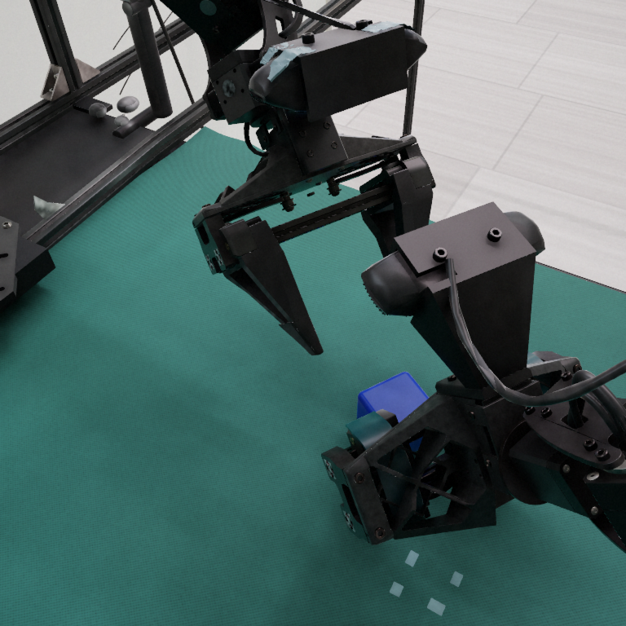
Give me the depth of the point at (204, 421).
45.0cm

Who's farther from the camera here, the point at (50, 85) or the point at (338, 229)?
the point at (50, 85)

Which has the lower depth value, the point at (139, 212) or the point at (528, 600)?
the point at (528, 600)

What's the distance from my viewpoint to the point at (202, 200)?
62.1cm

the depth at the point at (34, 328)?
51.3cm

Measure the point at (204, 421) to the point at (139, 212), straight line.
25.4cm

